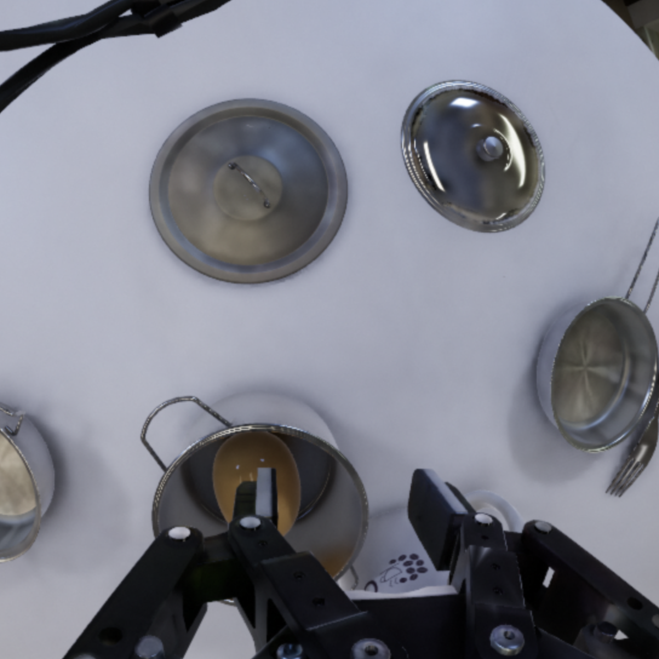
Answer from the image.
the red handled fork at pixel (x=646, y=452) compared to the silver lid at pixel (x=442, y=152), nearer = The silver lid.
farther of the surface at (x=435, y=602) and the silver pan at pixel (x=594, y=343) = The silver pan at pixel (x=594, y=343).
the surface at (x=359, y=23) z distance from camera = 22.1 cm.
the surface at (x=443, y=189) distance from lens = 23.5 cm.
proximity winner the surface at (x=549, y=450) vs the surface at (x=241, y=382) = The surface at (x=241, y=382).
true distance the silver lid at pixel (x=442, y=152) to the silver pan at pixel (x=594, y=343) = 15.6 cm.
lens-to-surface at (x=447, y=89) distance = 23.1 cm.
